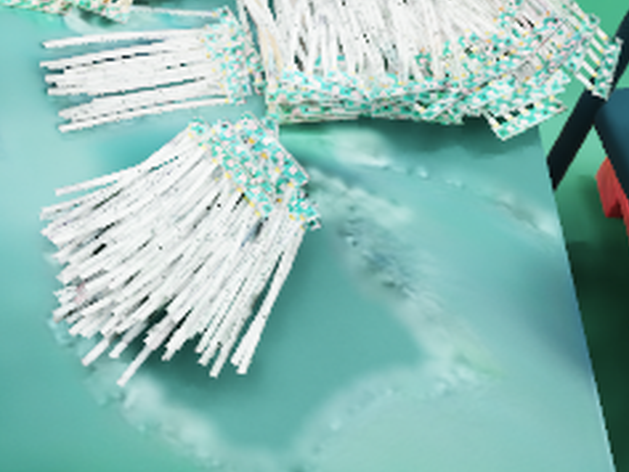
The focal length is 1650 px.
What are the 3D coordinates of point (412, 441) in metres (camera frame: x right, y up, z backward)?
(0.114, -0.240, -1.953)

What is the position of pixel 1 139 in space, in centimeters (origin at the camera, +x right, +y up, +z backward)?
(-39.5, 12.2, -206.6)

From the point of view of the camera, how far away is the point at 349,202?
7.001 feet

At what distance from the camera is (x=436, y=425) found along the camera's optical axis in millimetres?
1973

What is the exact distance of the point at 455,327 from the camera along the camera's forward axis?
6.759ft

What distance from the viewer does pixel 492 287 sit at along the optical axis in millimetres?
2108

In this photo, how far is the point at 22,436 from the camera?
1.842 m

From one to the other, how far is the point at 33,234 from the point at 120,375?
0.711 feet

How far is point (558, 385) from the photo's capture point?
204.6 cm

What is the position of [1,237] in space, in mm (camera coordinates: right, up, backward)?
(-378, -2, -1983)

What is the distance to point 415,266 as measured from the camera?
210.0cm

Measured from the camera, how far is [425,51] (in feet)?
7.201

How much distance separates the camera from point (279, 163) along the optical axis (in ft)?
6.576
